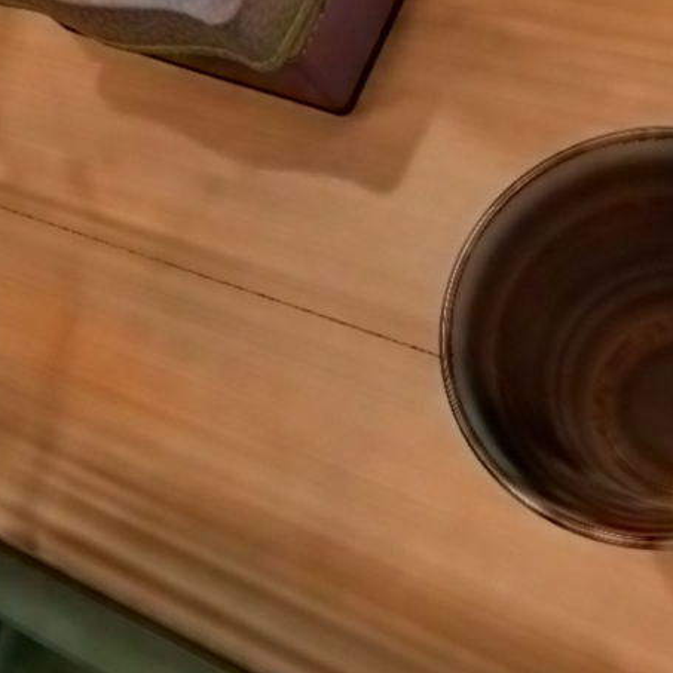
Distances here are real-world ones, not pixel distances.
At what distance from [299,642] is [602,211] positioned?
15.6 centimetres

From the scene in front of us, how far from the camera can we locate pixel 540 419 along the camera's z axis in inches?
9.32

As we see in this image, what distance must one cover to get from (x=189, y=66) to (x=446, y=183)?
0.10 metres

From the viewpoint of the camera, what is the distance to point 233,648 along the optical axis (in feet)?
1.01

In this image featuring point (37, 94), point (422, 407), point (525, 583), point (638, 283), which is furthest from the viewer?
point (37, 94)

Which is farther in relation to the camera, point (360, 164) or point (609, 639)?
point (360, 164)

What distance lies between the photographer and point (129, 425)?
33.8 centimetres

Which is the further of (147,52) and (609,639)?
(147,52)

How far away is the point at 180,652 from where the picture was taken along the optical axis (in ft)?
0.78

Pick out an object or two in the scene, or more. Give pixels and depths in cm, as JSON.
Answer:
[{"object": "dark cup", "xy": [669, 419], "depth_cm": 27.5}]

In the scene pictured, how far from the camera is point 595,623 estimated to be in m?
0.27

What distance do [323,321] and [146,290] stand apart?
65 millimetres

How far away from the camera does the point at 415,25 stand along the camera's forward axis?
1.080 ft

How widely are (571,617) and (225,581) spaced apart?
10.2 cm

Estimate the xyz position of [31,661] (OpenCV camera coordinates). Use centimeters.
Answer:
(-9.5, 10.1, 32.9)

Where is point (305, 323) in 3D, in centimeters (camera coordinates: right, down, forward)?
(-1.0, -0.4, 32.2)

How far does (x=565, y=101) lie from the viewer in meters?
0.31

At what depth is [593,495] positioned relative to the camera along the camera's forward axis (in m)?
0.22
